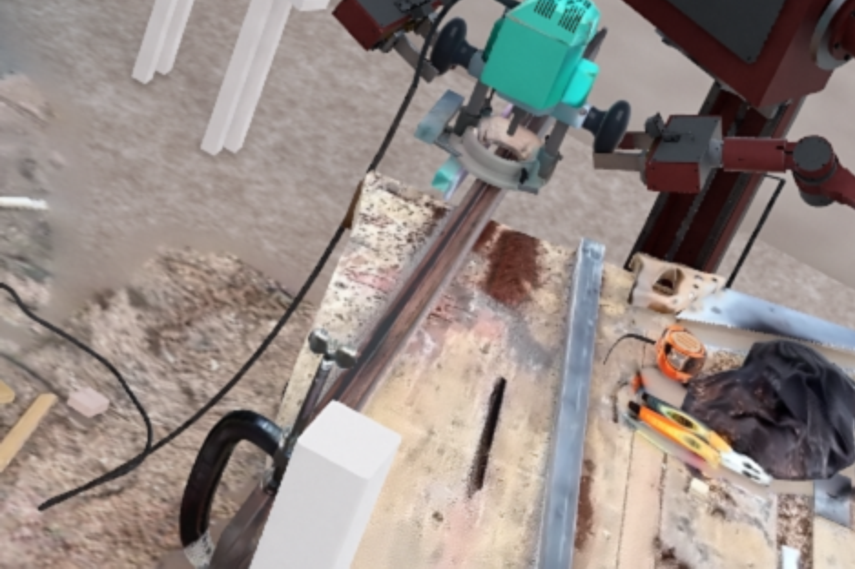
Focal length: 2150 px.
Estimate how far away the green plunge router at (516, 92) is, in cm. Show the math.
Real size ≈ 26.7 cm
Endpoints: (417, 126), (597, 66)
Size in pixels = sqrt((597 - 417)^2 + (126 - 66)^2) = 190 px
Depth = focal length * real size / size in pixels = 2150 * 26.7 / 190 = 302.1 cm
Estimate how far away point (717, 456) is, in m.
2.760
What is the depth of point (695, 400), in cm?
286.0
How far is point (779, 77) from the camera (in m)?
3.205
